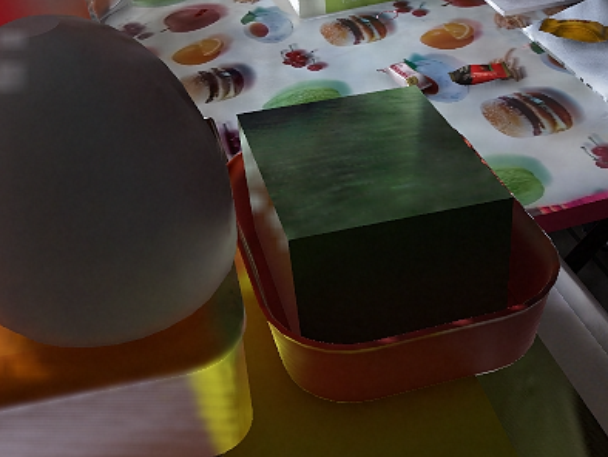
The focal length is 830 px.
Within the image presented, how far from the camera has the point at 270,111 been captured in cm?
55.6

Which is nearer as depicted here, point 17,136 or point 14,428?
point 17,136

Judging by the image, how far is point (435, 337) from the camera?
17.64 inches

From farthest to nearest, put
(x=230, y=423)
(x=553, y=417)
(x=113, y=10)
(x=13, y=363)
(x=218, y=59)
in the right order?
(x=113, y=10), (x=218, y=59), (x=553, y=417), (x=230, y=423), (x=13, y=363)

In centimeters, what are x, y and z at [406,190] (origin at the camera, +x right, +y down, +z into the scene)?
(5.8, -2.1, 46.8)

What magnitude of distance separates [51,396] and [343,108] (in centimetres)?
28.5

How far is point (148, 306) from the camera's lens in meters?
0.34

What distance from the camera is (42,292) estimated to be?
0.33m

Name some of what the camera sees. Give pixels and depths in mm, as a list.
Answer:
- red black snack pack (465, 77): 967 mm
- yellow peanut candy (597, 34): 1005 mm

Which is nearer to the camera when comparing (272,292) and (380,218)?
(380,218)

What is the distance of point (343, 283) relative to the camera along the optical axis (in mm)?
463

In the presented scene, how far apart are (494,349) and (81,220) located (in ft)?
0.85

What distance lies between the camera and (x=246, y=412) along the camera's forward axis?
408mm

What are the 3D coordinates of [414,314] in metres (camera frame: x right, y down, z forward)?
(0.065, 0.050, 0.490)

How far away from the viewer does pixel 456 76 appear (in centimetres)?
97.6

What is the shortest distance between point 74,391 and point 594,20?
91.8cm

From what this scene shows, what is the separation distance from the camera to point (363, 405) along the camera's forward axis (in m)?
0.47

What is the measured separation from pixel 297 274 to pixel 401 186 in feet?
0.26
